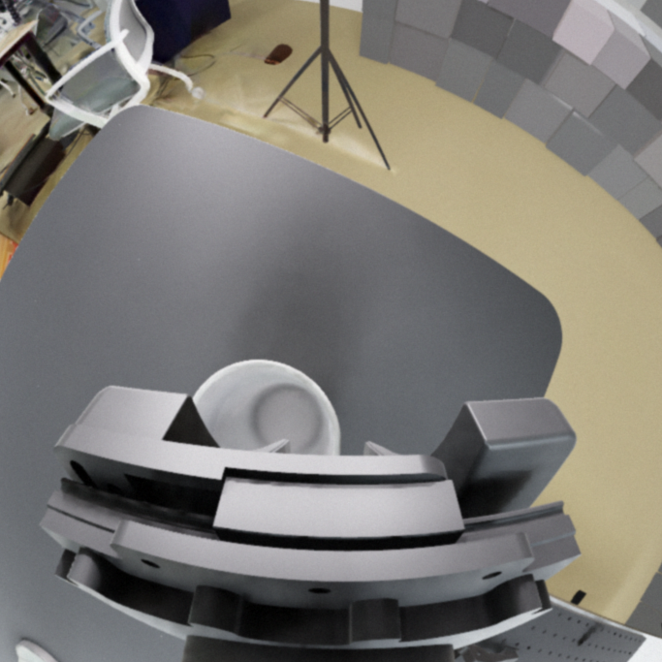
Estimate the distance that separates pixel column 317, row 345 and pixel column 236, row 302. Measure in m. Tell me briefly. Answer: roughly 0.087m
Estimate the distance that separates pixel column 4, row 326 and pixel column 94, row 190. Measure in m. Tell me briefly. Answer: roughly 0.229m
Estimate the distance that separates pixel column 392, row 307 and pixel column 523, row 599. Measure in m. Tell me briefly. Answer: roughly 0.281m
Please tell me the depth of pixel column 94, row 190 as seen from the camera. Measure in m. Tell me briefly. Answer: It's 0.324m away.
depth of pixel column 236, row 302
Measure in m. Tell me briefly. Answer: Depth: 0.299m.
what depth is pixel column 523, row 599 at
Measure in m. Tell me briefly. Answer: 0.027m, roughly.
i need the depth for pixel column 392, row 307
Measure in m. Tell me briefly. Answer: Depth: 0.300m.
